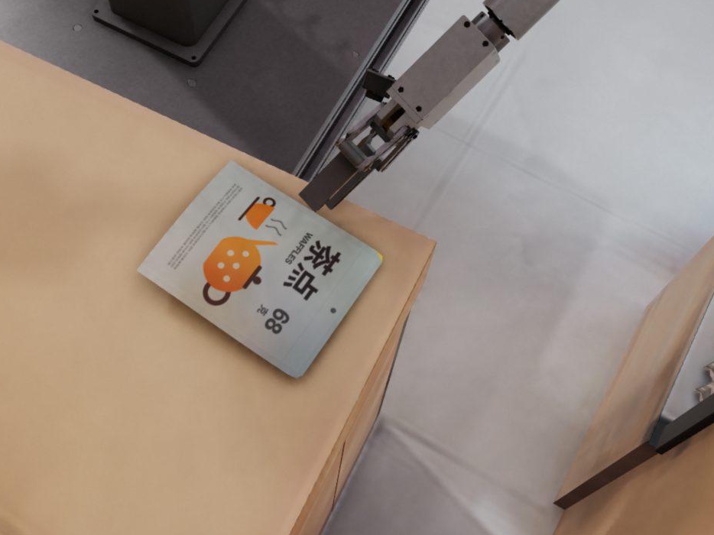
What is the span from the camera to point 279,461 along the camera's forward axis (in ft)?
2.67

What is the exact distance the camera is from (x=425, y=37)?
183.2cm

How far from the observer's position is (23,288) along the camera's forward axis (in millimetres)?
866

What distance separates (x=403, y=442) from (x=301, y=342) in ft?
2.31

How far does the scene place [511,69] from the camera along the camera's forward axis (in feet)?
5.95

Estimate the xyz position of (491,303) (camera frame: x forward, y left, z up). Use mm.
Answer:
(1608, -236, -64)

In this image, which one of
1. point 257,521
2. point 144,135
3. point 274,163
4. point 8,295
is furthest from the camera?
point 274,163

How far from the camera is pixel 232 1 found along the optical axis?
1.31m

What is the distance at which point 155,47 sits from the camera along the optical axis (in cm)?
127.7

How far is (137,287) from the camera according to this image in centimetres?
87.2

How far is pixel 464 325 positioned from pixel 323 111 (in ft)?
1.68

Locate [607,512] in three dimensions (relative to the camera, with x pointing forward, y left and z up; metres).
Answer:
(1.169, -0.320, -0.313)

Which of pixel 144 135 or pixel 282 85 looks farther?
pixel 282 85

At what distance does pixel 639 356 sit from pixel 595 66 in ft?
2.23

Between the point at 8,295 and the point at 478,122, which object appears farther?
the point at 478,122

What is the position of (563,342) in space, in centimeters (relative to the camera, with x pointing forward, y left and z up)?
(158.6, -35.9, -13.0)

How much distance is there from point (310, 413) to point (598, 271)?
37.38 inches

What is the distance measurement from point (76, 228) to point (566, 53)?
123.5cm

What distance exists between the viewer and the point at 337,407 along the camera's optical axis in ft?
2.74

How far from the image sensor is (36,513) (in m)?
0.79

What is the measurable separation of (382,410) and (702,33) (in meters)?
1.05

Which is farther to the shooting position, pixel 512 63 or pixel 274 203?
pixel 512 63

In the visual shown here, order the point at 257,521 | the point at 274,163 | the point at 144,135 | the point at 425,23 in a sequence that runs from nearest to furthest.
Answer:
1. the point at 257,521
2. the point at 144,135
3. the point at 274,163
4. the point at 425,23
